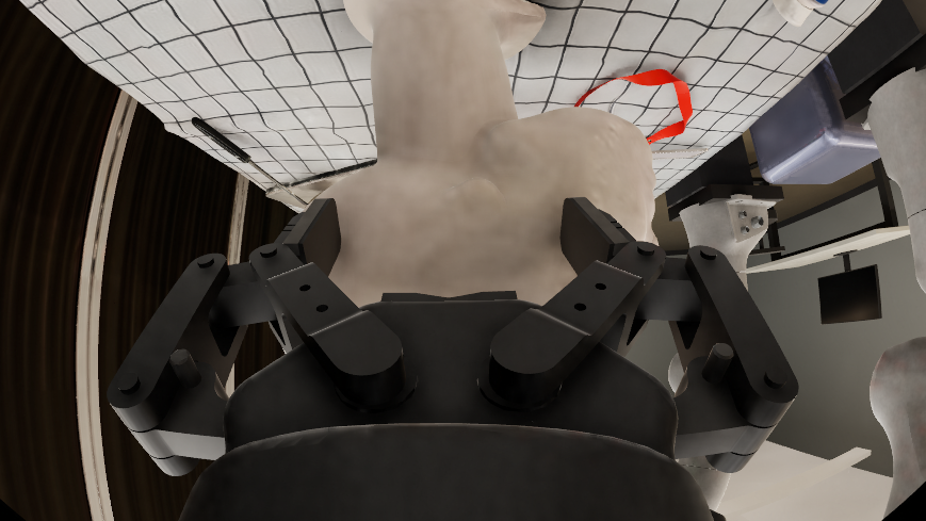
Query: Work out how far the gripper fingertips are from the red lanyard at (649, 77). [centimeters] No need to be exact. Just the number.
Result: 27
